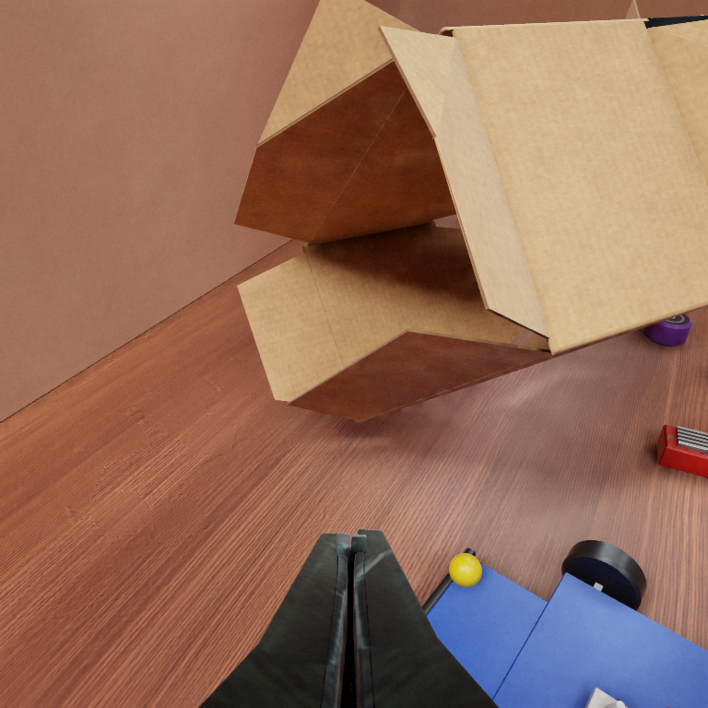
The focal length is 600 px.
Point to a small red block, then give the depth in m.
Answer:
(690, 454), 0.482 m

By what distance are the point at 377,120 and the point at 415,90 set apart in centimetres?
11.6

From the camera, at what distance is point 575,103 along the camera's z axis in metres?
0.27

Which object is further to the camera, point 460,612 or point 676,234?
point 460,612

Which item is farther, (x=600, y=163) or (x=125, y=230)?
(x=125, y=230)

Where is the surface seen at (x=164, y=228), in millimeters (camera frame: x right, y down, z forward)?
(-202, -134, 637)

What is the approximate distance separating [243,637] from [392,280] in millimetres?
280

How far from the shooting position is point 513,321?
20.9 cm

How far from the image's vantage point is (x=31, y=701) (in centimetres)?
32.6

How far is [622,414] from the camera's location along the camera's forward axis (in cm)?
55.7

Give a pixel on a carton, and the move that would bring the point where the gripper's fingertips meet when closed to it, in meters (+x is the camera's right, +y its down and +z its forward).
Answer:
[584, 247], offset (0.100, -0.082, 0.156)

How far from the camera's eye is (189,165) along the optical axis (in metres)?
0.65

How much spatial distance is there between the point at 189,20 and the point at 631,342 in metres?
0.57

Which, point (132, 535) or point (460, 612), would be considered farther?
point (132, 535)

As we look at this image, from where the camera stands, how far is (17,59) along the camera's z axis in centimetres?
44.8

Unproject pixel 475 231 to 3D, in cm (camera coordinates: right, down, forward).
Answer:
(4.1, -4.1, 20.1)

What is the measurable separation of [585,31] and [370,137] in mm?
115

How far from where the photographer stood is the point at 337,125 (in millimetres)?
317

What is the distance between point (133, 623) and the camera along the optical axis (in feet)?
1.20
